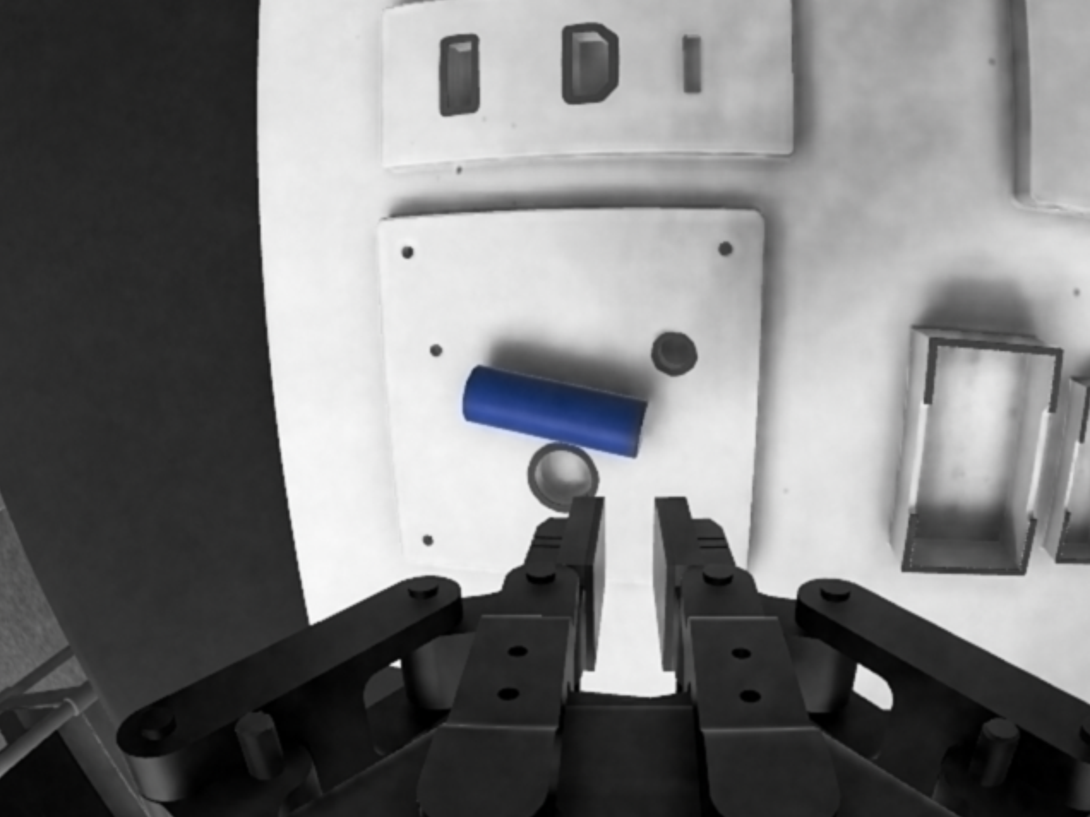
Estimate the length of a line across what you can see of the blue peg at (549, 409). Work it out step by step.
Real size: about 4.9 cm
Opposite edges: (464, 390), (644, 430)
Apparent size = sqrt((644 - 464)^2 + (430 - 390)^2) = 184 px
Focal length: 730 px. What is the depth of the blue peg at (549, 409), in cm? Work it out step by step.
Distance = focal length * real size / apparent size = 730 * 4.9 / 184 = 19.4 cm
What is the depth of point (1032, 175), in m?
0.158
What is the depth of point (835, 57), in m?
0.170
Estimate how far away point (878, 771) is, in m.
0.073
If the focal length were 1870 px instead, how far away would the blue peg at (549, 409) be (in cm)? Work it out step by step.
Distance = focal length * real size / apparent size = 1870 * 4.9 / 184 = 49.8 cm
